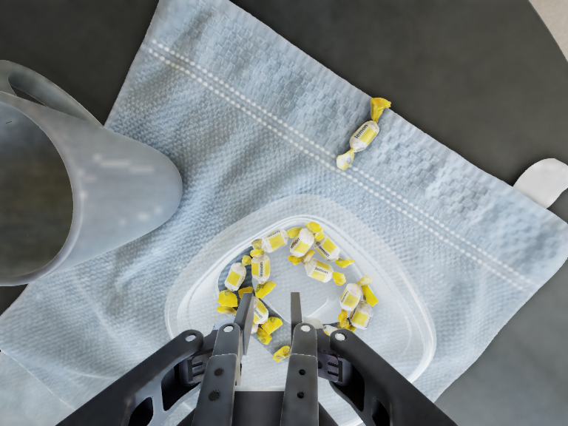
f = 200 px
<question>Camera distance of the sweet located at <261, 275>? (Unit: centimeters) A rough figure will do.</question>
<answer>18 cm</answer>
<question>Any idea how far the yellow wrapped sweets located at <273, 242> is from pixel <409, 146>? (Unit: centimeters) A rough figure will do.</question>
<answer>14 cm</answer>
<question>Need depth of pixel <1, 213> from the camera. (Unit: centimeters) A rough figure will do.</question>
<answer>12 cm</answer>
